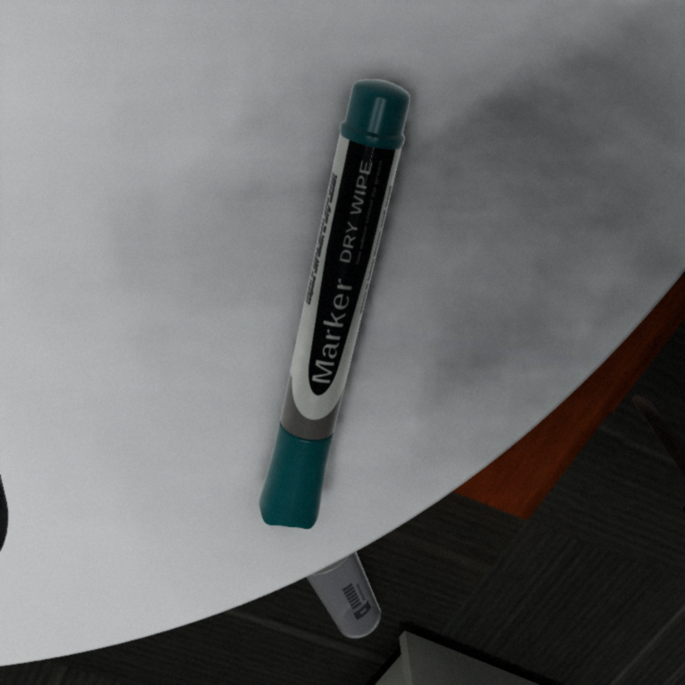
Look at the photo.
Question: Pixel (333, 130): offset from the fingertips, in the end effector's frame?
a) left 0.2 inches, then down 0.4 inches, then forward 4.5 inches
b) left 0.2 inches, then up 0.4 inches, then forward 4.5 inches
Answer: b

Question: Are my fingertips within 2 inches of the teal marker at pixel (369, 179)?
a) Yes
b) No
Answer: b

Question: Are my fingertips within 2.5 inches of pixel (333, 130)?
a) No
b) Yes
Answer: a

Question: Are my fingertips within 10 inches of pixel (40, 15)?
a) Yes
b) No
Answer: a

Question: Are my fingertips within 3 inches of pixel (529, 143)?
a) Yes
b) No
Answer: b

